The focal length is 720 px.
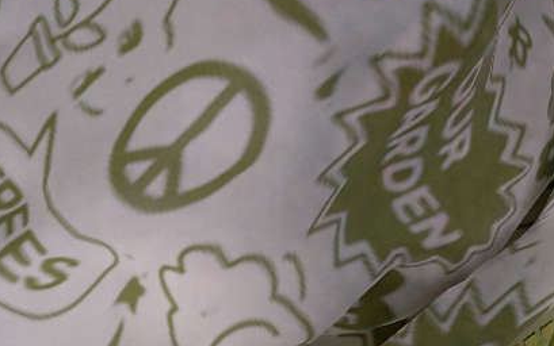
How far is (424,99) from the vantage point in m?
0.126

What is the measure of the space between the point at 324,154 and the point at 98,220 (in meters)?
0.045

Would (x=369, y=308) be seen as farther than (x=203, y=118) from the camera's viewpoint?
Yes

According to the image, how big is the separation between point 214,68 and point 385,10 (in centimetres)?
3.2

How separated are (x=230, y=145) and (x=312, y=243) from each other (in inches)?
0.98

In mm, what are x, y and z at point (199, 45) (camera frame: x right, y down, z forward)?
(-14, -23, 134)

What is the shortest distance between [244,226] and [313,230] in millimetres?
13

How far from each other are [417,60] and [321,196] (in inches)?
1.24

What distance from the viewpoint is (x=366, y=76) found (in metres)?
0.130

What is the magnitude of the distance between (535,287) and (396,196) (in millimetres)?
37

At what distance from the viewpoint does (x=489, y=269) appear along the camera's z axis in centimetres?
15.0

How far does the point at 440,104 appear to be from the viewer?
12.8 cm

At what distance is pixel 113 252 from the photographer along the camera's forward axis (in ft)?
0.497

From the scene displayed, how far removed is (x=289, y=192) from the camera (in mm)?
137

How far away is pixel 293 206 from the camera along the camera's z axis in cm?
13.9

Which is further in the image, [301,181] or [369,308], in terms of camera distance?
[369,308]

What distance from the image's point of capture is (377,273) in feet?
0.478

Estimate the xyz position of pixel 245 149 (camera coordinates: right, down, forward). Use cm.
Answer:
(-0.6, -0.4, 13.6)

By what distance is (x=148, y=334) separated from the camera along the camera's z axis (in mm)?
162

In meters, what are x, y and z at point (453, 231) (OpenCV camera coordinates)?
(0.035, 0.012, 0.142)
